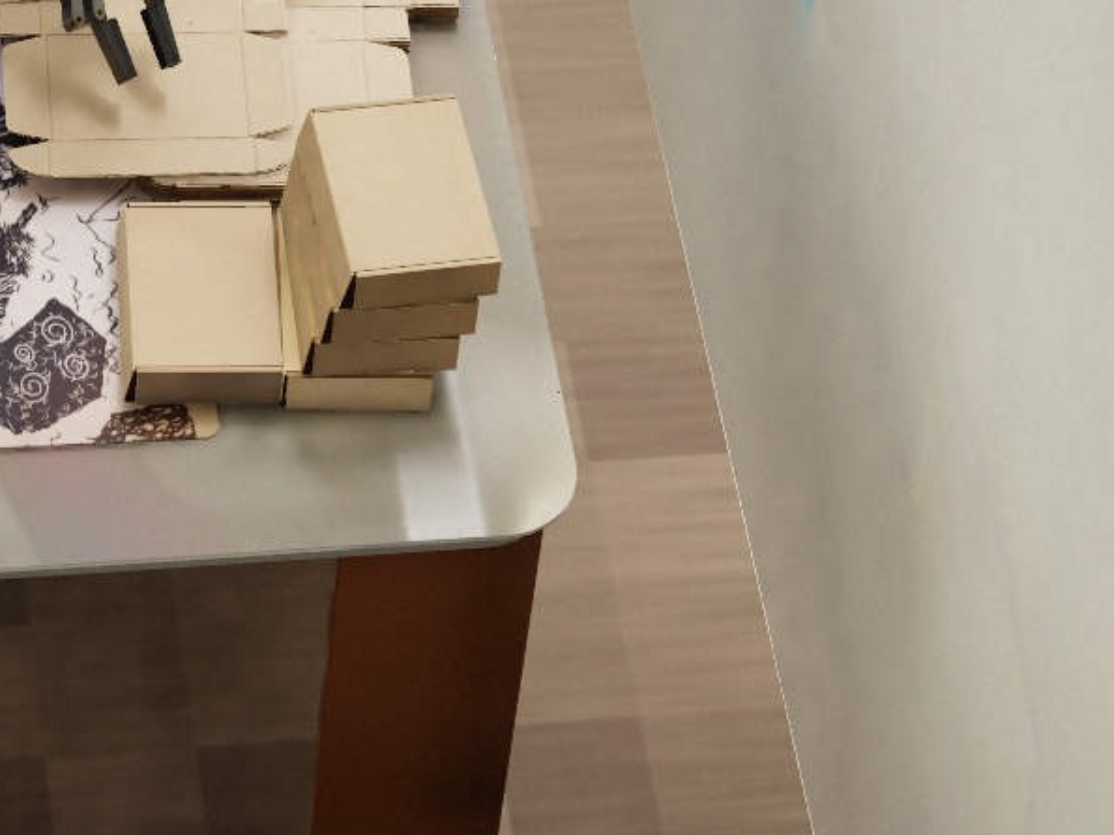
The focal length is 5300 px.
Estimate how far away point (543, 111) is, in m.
5.599
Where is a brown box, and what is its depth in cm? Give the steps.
Position in the image: (418, 163)
Opposite edges: (316, 223), (478, 182)
Size in the image = sqrt((478 - 316)**2 + (223 - 182)**2) = 167 px
Real size ~ 13.7 cm
Distance = focal length * real size / size in the image = 5300 * 13.7 / 167 = 434.8 cm
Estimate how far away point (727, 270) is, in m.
5.276
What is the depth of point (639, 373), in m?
5.381
